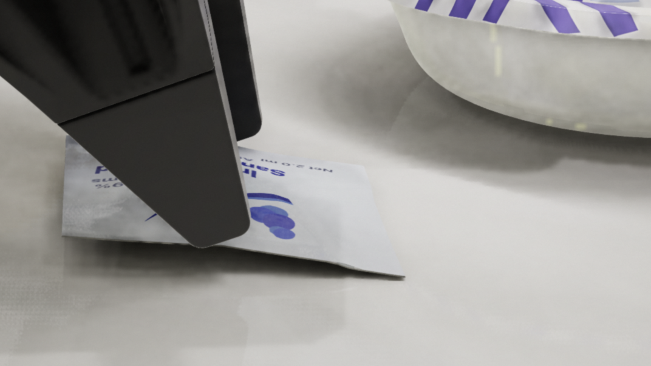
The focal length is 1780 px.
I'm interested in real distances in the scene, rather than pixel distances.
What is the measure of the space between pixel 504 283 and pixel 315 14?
0.189 m

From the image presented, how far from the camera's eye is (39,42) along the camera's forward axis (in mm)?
287

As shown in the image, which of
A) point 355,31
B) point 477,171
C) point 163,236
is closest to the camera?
point 163,236

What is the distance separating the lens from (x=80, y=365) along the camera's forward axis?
283mm

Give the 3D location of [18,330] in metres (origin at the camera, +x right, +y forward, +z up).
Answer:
(-0.051, 0.294, -0.024)

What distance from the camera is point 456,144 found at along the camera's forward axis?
39.3 centimetres

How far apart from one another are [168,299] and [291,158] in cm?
6.6

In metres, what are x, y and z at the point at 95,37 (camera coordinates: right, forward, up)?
(-0.038, 0.291, 0.024)

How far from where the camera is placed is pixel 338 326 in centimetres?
30.0

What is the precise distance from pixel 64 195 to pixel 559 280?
0.094 metres

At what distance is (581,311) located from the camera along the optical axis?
310 mm

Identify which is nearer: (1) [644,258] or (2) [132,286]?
(2) [132,286]

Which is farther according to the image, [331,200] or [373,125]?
[373,125]

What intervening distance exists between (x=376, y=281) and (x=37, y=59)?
7.4 centimetres

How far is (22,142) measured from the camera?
0.384 meters

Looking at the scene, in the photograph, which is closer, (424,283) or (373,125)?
(424,283)

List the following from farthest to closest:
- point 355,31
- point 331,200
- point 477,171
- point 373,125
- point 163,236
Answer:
point 355,31 > point 373,125 > point 477,171 > point 331,200 > point 163,236

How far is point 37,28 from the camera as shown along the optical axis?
286mm

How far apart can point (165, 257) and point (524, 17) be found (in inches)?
3.63

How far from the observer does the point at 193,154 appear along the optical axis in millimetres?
303

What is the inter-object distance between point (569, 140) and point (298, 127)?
0.199 ft

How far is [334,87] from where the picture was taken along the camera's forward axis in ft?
1.412

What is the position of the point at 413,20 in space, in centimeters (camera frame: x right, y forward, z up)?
(2.0, 41.1, 3.8)
